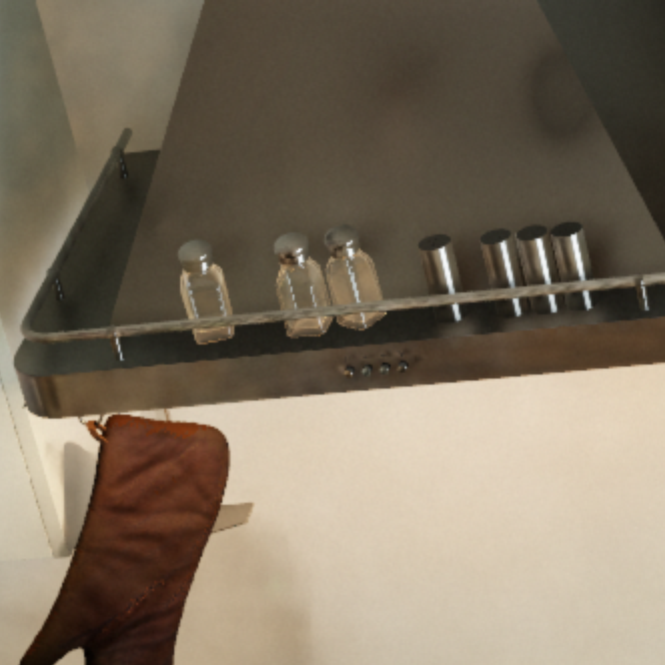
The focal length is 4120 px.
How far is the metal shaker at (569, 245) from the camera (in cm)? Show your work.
Physical size ≈ 5.6 cm
Edge pixels: (564, 222), (577, 280)
Size in pixels = √((577 − 564)² + (280 − 222)²) = 59 px
Depth = focal length × physical size / size in pixels = 4120 × 5.6 / 59 = 391.1 cm
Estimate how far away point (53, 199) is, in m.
4.365
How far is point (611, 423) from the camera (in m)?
4.486
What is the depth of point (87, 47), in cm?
437.9
